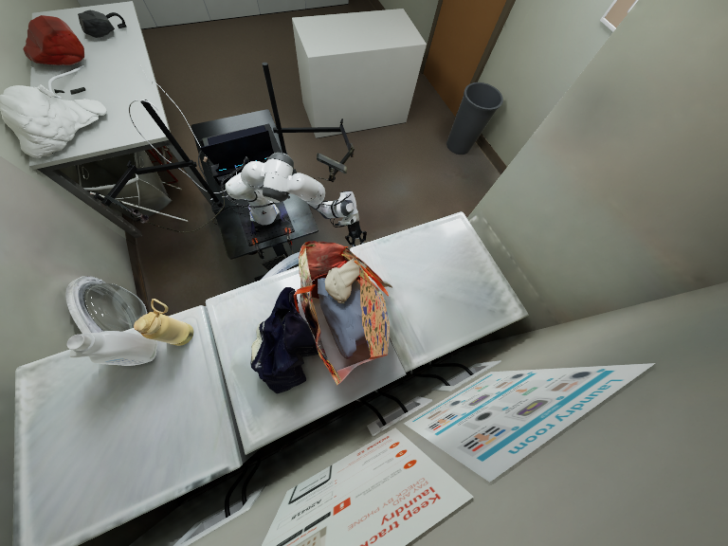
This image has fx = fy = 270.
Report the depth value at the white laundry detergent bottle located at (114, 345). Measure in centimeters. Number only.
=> 89.4
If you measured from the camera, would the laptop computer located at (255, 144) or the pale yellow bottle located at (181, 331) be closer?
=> pale yellow bottle
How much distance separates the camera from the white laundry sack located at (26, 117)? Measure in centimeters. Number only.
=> 148.6
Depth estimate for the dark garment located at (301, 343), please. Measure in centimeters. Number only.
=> 97.8
